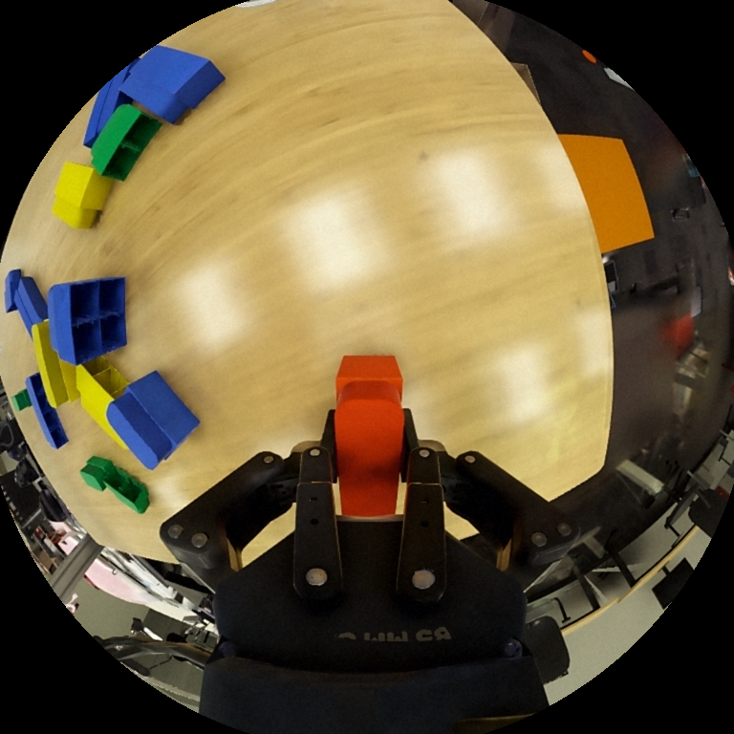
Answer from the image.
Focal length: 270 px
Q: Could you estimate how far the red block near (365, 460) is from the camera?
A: about 11.1 centimetres
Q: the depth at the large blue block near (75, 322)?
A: about 11.1 centimetres
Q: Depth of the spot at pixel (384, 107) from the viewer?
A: about 11.8 centimetres
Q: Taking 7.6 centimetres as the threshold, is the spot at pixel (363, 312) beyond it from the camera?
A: yes
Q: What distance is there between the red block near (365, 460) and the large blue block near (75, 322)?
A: about 23.4 centimetres
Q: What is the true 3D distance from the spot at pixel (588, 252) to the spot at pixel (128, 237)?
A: about 38.2 centimetres
